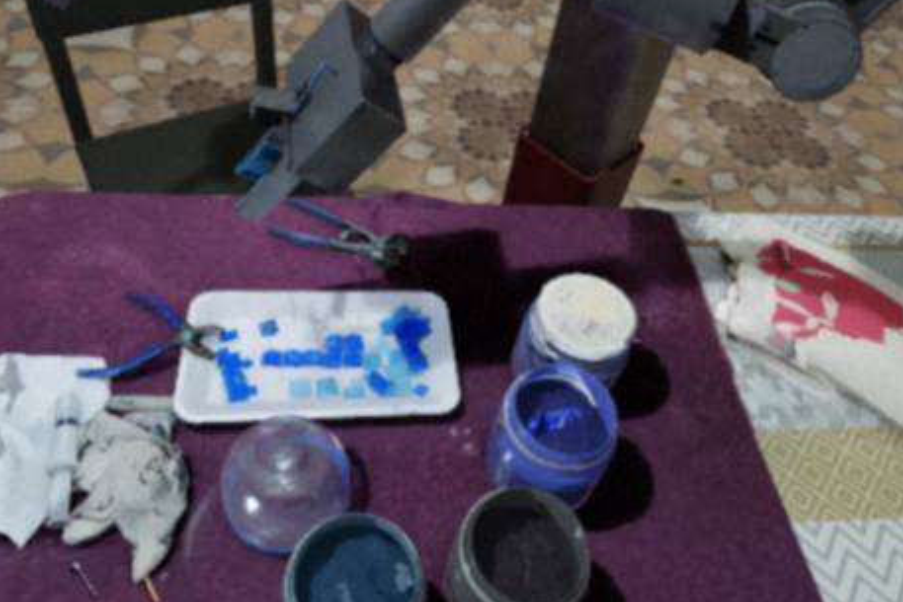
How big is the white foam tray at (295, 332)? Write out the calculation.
True size ≈ 28.2 cm
Edges: (179, 357), (454, 357)
Apparent size = 454 - 179 = 275 px
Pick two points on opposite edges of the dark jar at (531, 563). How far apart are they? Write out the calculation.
True size ≈ 11.4 cm
Edges: (447, 563), (590, 563)
Apparent size = 590 - 447 = 143 px
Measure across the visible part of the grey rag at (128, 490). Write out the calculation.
True size ≈ 10.6 cm
Edges: (73, 475), (185, 507)
Apparent size = √((185 - 73)² + (507 - 475)²) = 116 px
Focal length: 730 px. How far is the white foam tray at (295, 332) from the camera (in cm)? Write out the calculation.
Distance = focal length · true size / apparent size = 730 · 28.2 / 275 = 74.9 cm
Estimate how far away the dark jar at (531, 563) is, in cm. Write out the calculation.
Distance = focal length · true size / apparent size = 730 · 11.4 / 143 = 58.2 cm
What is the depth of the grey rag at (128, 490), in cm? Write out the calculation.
Distance = focal length · true size / apparent size = 730 · 10.6 / 116 = 66.7 cm
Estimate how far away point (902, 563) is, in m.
0.69
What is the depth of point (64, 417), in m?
0.67
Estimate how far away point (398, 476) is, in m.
0.70
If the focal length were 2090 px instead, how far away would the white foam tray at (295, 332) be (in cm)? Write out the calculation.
Distance = focal length · true size / apparent size = 2090 · 28.2 / 275 = 214.3 cm
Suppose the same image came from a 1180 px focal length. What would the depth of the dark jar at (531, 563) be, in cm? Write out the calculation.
Distance = focal length · true size / apparent size = 1180 · 11.4 / 143 = 94.1 cm
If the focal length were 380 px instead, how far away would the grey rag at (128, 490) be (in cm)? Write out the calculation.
Distance = focal length · true size / apparent size = 380 · 10.6 / 116 = 34.7 cm
